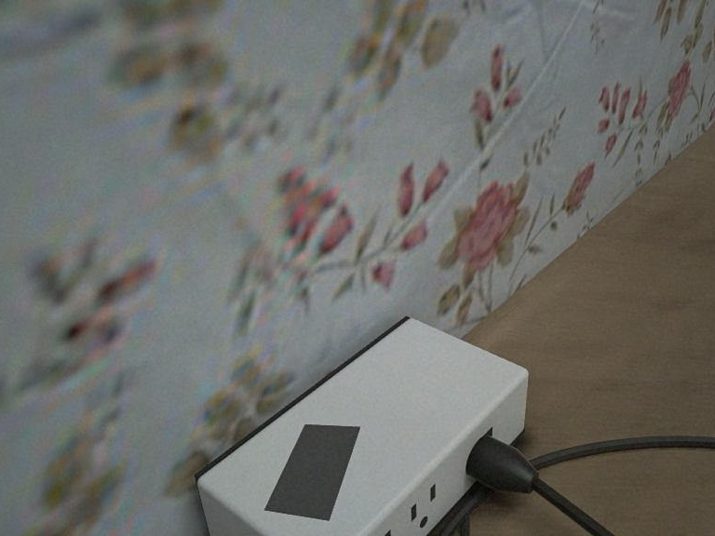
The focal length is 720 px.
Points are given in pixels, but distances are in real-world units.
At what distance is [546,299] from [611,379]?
0.264ft

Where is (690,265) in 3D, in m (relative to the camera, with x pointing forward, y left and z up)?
(0.478, -0.223, 0.002)

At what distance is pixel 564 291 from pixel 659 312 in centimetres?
5.8

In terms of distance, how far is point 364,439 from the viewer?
0.994 ft

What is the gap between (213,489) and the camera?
28.5cm

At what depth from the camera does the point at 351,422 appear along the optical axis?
0.312 meters

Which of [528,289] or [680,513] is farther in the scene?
[528,289]

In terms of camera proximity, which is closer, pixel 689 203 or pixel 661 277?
pixel 661 277

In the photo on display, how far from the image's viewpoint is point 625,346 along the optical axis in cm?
41.0

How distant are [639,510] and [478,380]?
0.291ft

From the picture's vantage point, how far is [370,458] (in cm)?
29.4

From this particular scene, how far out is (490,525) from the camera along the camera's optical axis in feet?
1.023

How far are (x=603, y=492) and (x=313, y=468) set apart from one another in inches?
5.30

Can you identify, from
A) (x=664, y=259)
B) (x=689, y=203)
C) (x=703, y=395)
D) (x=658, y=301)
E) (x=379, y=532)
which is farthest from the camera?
(x=689, y=203)

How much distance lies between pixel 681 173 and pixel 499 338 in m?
0.284

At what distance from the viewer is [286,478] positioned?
28.7 cm

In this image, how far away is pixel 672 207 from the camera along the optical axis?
0.550m

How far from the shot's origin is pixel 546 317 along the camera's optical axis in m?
0.438

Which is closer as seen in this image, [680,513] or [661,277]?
[680,513]

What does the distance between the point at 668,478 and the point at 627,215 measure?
0.262 metres

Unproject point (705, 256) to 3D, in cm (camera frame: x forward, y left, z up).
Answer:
(48.7, -23.7, 0.8)

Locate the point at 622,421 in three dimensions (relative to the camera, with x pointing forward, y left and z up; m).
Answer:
(0.360, -0.133, -0.077)

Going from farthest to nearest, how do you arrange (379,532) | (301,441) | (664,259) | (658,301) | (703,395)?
(664,259) → (658,301) → (703,395) → (301,441) → (379,532)
